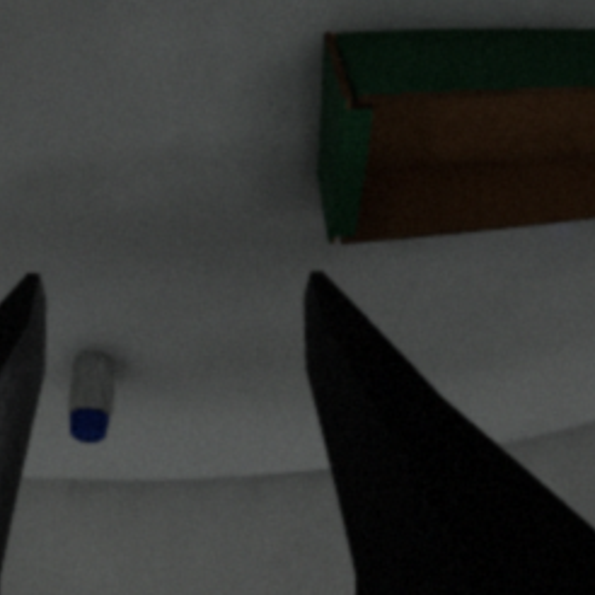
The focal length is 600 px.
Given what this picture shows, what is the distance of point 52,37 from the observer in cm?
14.9

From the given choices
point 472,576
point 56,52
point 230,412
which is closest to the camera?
point 472,576

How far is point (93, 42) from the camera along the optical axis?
153 millimetres

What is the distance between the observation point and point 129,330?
0.286 metres

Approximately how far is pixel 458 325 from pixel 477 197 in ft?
0.431

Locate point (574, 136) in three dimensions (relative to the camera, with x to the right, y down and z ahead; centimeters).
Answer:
(10.8, -5.6, 20.8)

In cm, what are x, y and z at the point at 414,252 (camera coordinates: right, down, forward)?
(5.2, -1.8, 26.0)

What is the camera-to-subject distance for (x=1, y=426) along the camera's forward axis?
8.4cm

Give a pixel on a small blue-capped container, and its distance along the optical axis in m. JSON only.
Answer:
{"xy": [95, 393], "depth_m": 0.286}

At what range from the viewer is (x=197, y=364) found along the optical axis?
12.68 inches

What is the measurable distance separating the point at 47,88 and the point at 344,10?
9.4 centimetres

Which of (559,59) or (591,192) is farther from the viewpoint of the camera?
(591,192)

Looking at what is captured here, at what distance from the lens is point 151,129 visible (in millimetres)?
184

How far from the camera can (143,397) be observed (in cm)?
35.4

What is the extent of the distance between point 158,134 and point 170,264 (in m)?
0.072

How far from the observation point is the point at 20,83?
16.0 cm

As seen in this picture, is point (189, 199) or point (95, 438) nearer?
point (189, 199)
